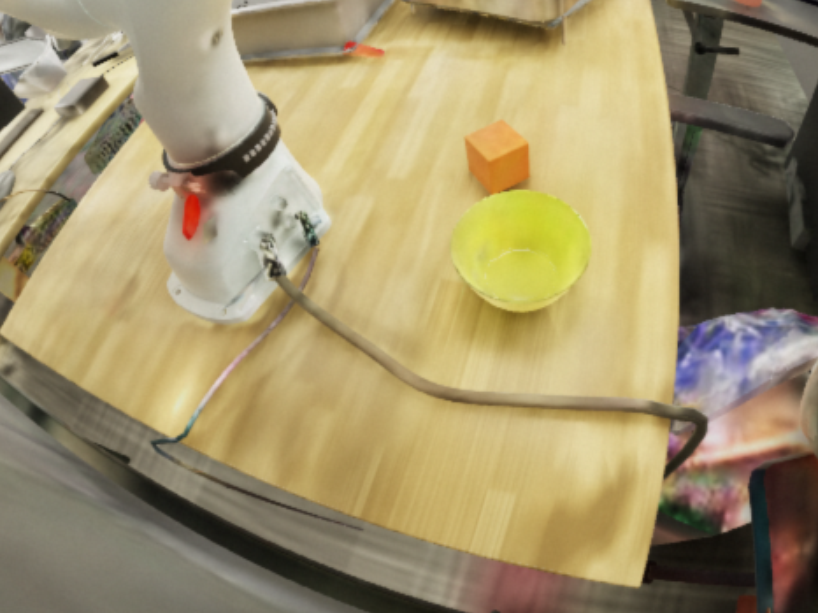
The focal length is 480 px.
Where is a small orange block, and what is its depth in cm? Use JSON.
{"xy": [497, 148], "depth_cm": 47.5}
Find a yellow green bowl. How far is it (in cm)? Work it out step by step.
Location: (541, 250)
Edge pixels: (475, 292), (565, 202)
Apparent span = √((565 - 475)² + (292 - 202)²) = 127 px
Real span ≈ 11.6 cm
Distance = focal length · real span / apparent span = 480 · 11.6 / 127 = 43.8 cm
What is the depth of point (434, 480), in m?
0.362
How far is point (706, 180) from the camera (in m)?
1.311
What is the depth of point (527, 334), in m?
0.414
